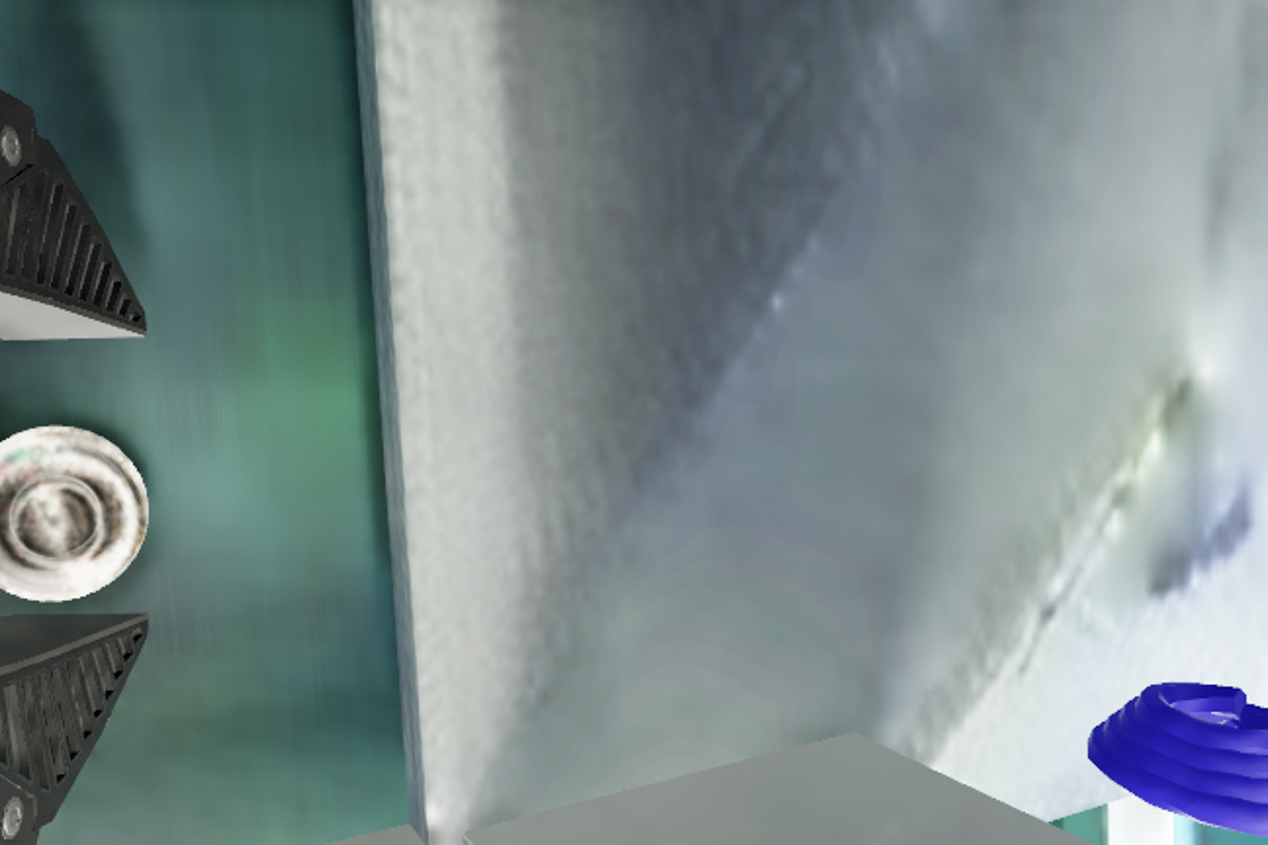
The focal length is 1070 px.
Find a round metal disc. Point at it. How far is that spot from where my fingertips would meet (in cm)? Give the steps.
Where the fingertips would meet: pixel (82, 475), depth ≈ 20.3 cm
Round metal disc: pixel (89, 497), depth ≈ 21.5 cm
Ahead = object depth − fingertip depth = 21.5 − 20.3 = 1.2 cm
Right of the fingertips ≈ -0.4 cm
Down from the fingertips ≈ 0.5 cm
Straight-line distance = √(ahead² + right² + down²) = √(1.2² + (-0.4)² + 0.5²) = 1.4 cm
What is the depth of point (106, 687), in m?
0.18
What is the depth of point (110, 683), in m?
0.18
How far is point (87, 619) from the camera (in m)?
0.19
